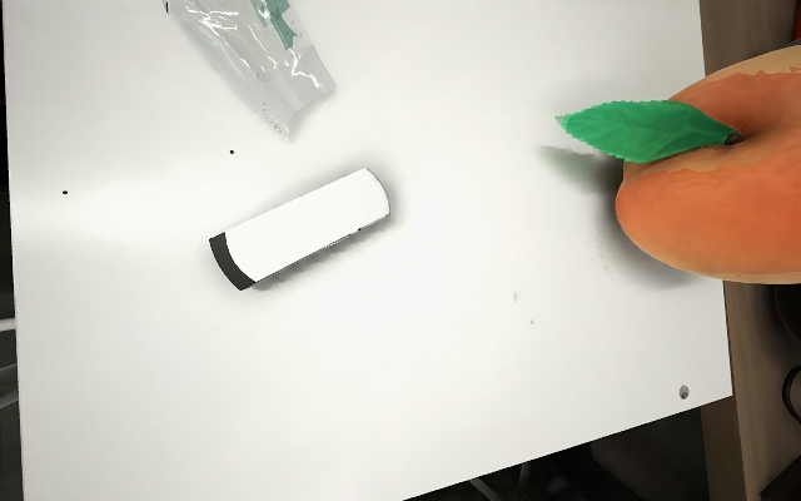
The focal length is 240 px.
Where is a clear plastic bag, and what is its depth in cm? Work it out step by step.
Position in the image: (245, 38)
Endpoints: (219, 75), (293, 10)
Size in pixels = sqrt((293 - 219)^2 + (75 - 10)^2) = 98 px
Physical size: about 3.1 cm
Distance from the camera = focal length * physical size / size in pixels = 240 * 3.1 / 98 = 7.6 cm
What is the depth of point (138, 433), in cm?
7.1
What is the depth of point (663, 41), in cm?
12.9
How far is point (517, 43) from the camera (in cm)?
10.7
